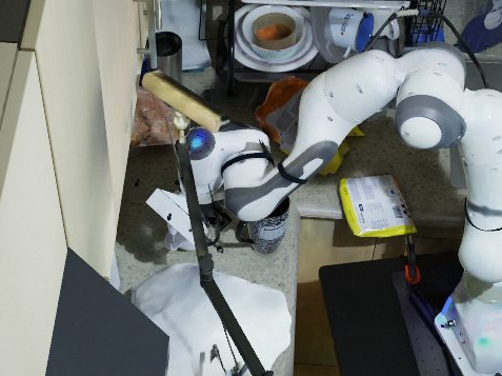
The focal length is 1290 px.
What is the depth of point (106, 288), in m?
1.651
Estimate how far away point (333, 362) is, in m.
3.443
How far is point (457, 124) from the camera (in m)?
2.149
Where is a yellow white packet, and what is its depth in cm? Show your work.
Position in the image: (360, 197)
Endpoints: (344, 210), (405, 201)
Size in pixels = √((405 − 344)² + (210 − 201)²) = 62 px
Real size ≈ 13.5 cm
Distance = focal length × real size ÷ size in pixels = 1290 × 13.5 ÷ 62 = 280.9 cm
